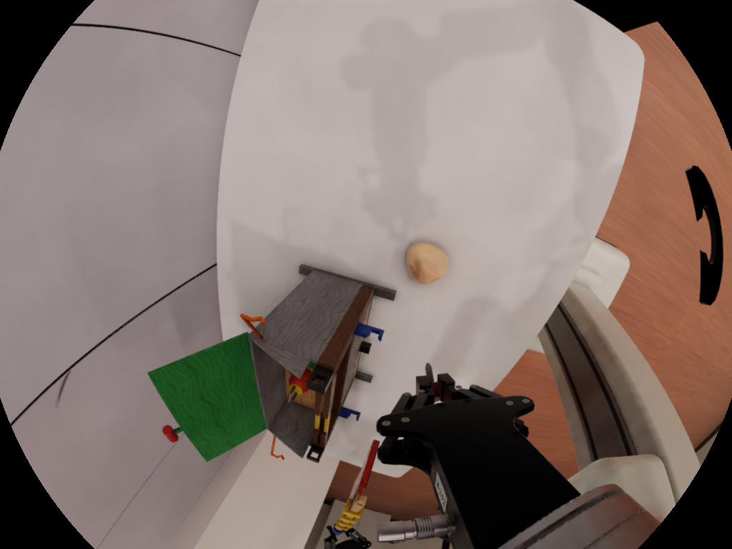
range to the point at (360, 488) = 22.1 cm
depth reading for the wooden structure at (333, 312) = 32.7 cm
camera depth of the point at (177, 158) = 29.1 cm
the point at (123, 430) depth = 27.7 cm
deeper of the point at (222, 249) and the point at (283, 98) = The point at (222, 249)
